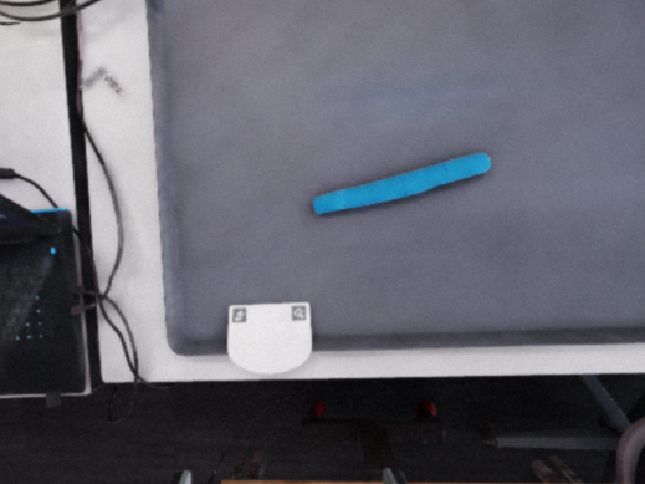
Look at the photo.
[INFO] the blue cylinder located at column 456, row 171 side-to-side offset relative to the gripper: 22.6cm to the right
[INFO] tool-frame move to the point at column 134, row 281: 23.5cm to the left, 3.1cm up, 37.2cm forward
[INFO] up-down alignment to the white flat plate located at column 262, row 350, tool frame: 5.9cm down
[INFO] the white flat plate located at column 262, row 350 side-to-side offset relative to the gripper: 3.3cm to the left
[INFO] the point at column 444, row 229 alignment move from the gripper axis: 22.1cm to the right, 11.0cm up
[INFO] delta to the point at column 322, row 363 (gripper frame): 5.3cm to the right, 8.5cm down, 34.9cm forward
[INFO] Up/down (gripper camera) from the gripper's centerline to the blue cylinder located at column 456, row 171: up
